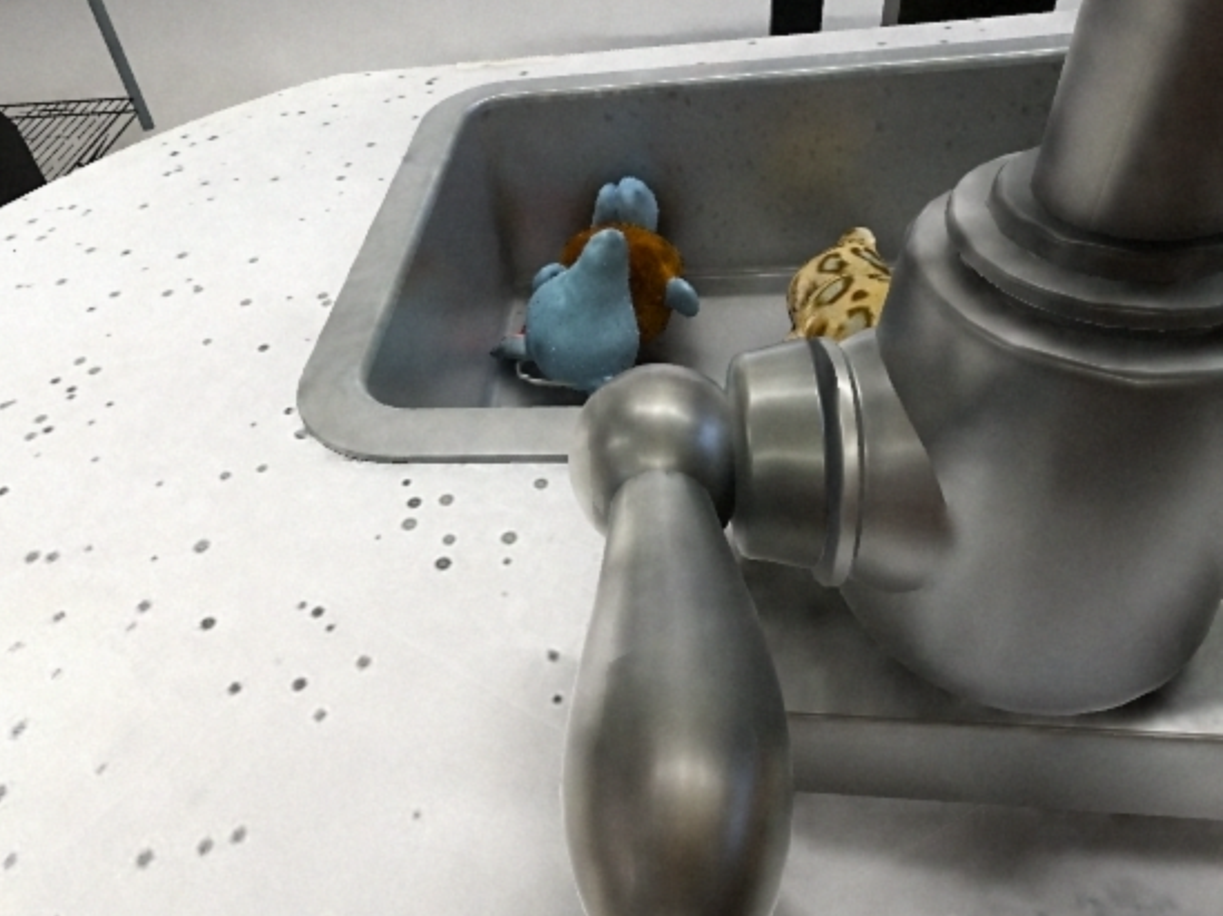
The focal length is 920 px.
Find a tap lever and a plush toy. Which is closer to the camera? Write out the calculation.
Tap lever: pixel (664, 816), depth ≈ 6.7 cm
Plush toy: pixel (602, 295), depth ≈ 27.2 cm
Depths: 6.7 < 27.2
Answer: tap lever
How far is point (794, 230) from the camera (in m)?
0.32
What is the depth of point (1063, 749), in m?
0.11
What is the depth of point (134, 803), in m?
0.14
